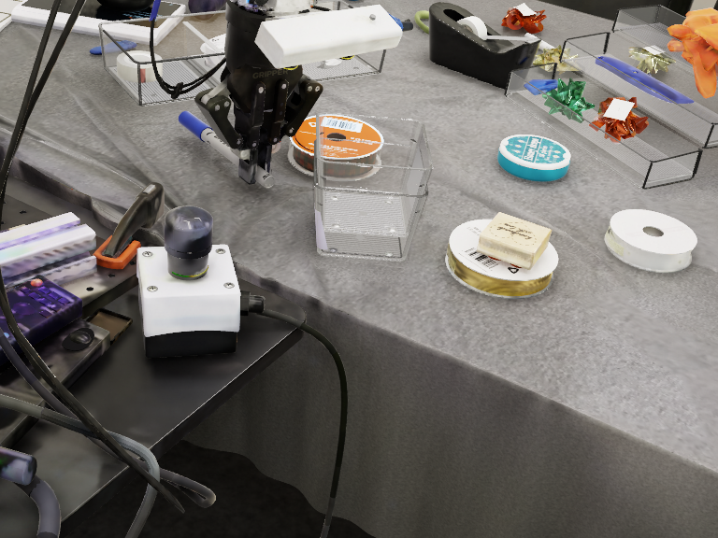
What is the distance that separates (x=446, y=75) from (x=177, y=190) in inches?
18.51

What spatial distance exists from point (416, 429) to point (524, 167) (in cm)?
34.2

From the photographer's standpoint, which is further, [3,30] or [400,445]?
[3,30]

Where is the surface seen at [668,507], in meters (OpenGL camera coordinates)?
(0.235, -0.181, -0.799)

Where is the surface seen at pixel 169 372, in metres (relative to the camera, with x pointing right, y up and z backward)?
(-0.142, -0.078, -0.782)

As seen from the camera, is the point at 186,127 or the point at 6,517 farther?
the point at 186,127

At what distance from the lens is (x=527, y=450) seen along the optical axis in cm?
84.5

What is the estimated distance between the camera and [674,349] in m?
0.88

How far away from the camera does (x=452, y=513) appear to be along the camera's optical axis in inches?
36.55

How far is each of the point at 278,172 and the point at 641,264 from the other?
14.54 inches

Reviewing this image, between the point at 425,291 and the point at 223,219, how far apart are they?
0.670 ft

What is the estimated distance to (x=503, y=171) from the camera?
112.8 centimetres

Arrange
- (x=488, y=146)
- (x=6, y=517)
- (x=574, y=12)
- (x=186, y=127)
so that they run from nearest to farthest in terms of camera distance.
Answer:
(x=6, y=517) → (x=186, y=127) → (x=488, y=146) → (x=574, y=12)

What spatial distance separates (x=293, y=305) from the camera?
2.861ft

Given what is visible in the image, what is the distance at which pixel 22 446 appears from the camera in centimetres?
69.9

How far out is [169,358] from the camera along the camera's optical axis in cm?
79.6

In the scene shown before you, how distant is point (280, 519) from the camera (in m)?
1.63
